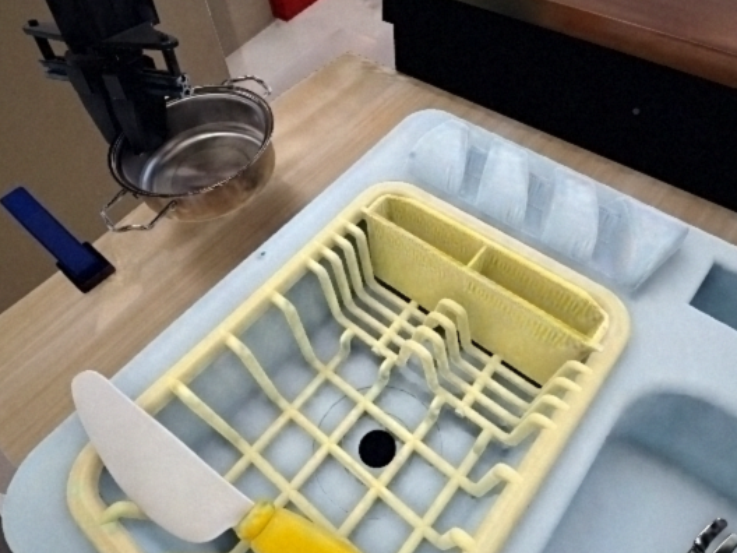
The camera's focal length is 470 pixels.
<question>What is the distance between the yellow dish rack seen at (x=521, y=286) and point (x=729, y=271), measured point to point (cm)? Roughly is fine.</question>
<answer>9 centimeters</answer>
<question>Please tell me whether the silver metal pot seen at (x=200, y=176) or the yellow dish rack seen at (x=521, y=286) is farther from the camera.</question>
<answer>the silver metal pot</answer>
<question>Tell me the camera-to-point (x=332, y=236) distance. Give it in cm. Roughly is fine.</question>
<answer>21 centimeters</answer>
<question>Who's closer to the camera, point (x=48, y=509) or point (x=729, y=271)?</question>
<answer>point (x=48, y=509)</answer>
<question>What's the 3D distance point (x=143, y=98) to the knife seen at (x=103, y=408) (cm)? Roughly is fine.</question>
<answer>19 centimeters</answer>
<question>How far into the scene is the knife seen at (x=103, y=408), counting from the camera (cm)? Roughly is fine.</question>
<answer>16 centimeters</answer>
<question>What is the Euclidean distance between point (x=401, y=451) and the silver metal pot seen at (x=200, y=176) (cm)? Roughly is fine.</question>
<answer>22 centimeters</answer>
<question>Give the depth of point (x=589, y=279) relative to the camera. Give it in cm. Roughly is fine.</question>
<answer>19 centimeters</answer>
